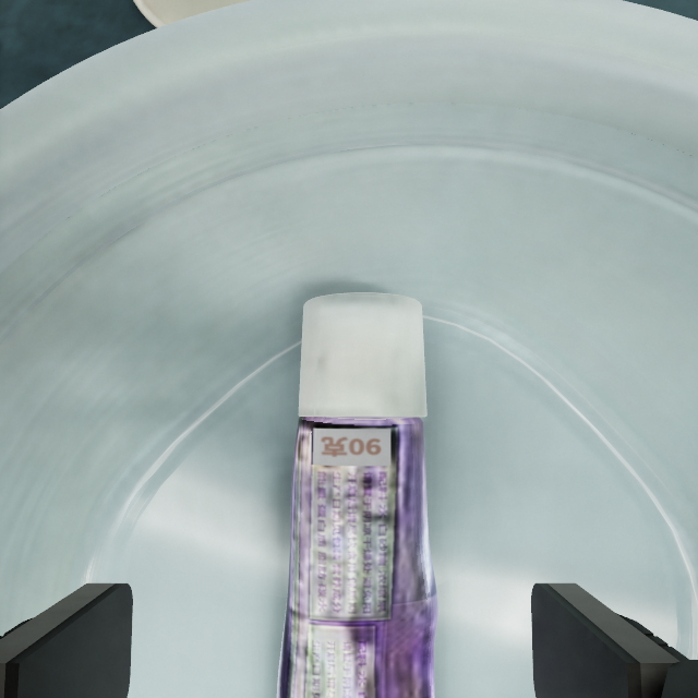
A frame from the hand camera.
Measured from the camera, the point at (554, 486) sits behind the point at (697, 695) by 11.7cm.
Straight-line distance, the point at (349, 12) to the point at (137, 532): 15.0cm.
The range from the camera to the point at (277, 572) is 17.6cm.
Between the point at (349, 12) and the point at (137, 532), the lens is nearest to the point at (349, 12).
